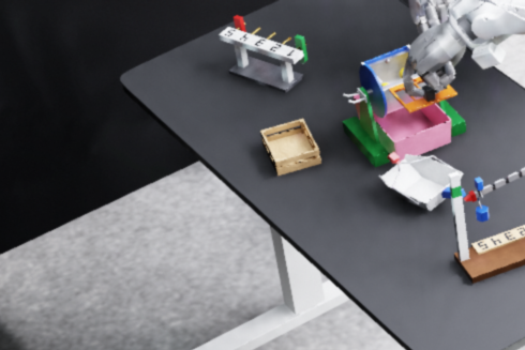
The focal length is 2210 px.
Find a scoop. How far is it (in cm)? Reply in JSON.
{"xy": [415, 181], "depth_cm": 414.5}
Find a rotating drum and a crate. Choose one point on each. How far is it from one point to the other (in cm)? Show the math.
Rotating drum: at (374, 100), depth ≈ 419.9 cm
Crate: at (293, 143), depth ≈ 430.2 cm
Difference in the image plane ≈ 16.9 cm
Depth difference = 430.2 - 419.9 = 10.3 cm
Distance = sqrt(difference in the image plane^2 + depth difference^2) = sqrt(16.9^2 + 10.3^2) = 19.8 cm
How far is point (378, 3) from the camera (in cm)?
464.6
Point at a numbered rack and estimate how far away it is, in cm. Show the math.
Pixel: (269, 78)
Edge pixels: (252, 81), (267, 37)
Size in pixels = sqrt((267 - 252)^2 + (81 - 37)^2) = 46 px
Actual size ≈ 9.8 cm
Distance from the camera = focal length * actual size / size in pixels = 2210 * 9.8 / 46 = 470.8 cm
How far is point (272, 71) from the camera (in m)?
4.50
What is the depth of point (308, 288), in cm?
502.8
